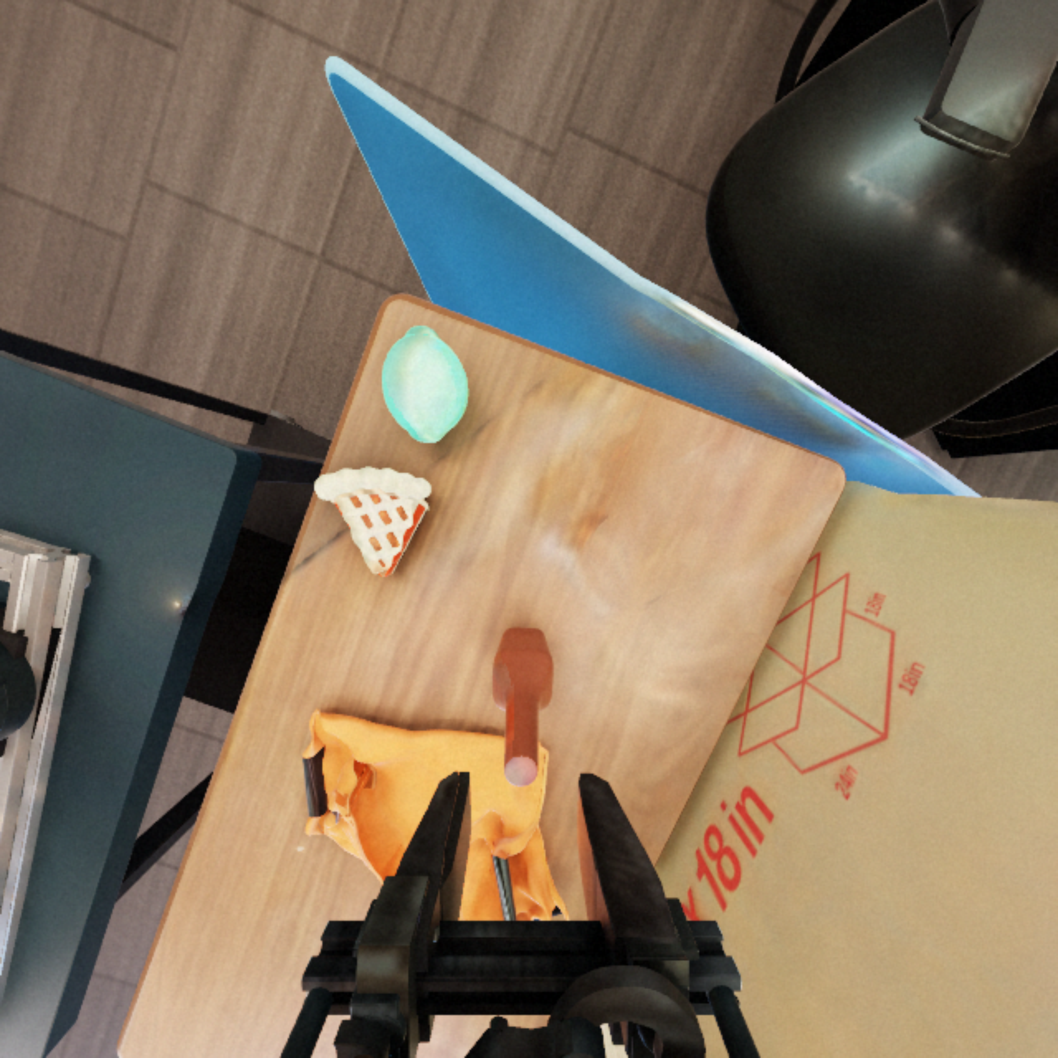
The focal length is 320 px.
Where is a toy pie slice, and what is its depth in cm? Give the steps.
Position in the image: (387, 501)
Endpoints: (350, 528), (422, 477)
Span in pixels = sqrt((422 - 350)^2 + (528 - 477)^2) = 88 px
True span: about 5.6 cm
Depth = focal length * true span / span in pixels = 320 * 5.6 / 88 = 20.4 cm
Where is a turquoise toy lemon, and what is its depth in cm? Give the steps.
Position in the image: (433, 376)
Endpoints: (393, 415), (455, 353)
Span in pixels = sqrt((455 - 393)^2 + (415 - 353)^2) = 88 px
True span: about 4.7 cm
Depth = focal length * true span / span in pixels = 320 * 4.7 / 88 = 17.1 cm
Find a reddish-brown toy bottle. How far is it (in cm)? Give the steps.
Position in the image: (533, 676)
Endpoints: (498, 706), (547, 706)
Span in pixels = 547 - 498 = 49 px
True span: about 2.7 cm
Depth = focal length * true span / span in pixels = 320 * 2.7 / 49 = 17.6 cm
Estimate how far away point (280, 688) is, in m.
0.229
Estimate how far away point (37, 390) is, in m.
0.205
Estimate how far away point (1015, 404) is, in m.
0.774
